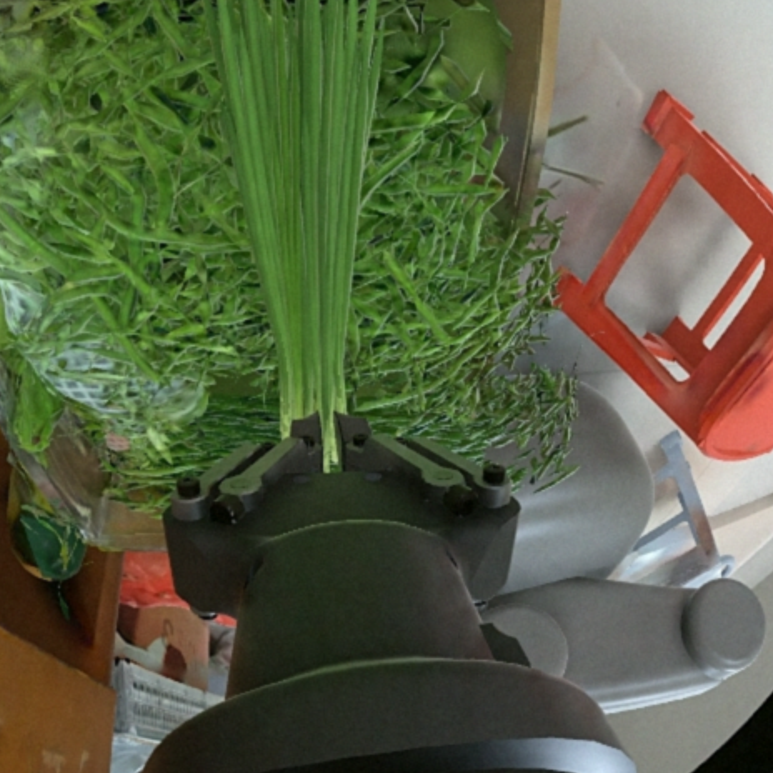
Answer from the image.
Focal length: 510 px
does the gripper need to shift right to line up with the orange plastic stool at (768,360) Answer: Yes
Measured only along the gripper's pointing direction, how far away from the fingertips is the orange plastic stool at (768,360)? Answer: Approximately 2.6 inches
